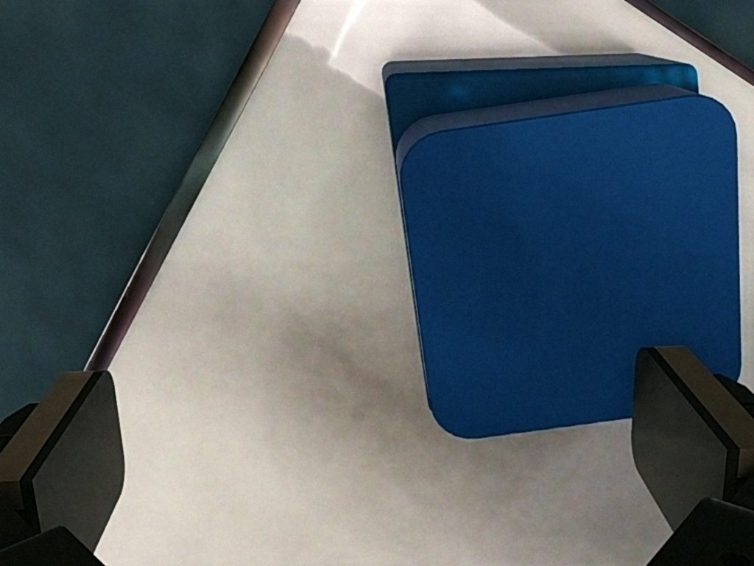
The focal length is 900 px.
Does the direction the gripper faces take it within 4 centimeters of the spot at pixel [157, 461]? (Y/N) N
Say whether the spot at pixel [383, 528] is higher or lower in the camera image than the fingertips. In the camera image, the spot at pixel [383, 528] appears lower than the fingertips.
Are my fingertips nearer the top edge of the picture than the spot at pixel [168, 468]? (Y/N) Y.
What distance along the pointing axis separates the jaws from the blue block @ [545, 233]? 2.1 centimeters in the pointing direction.
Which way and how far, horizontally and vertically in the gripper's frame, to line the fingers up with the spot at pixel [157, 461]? Shift 5.9 centimeters left and 5.7 centimeters down.
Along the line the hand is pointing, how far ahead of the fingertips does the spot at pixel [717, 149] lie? 2.1 centimeters along the approach axis.
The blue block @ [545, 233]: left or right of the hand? The blue block @ [545, 233]? right.
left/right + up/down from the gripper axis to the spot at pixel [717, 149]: It's 6.3 centimeters right and 3.9 centimeters up.
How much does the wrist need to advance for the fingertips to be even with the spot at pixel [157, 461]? 8.1 centimeters in the pointing direction.
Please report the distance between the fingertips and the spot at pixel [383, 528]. The gap is 11.3 centimeters.
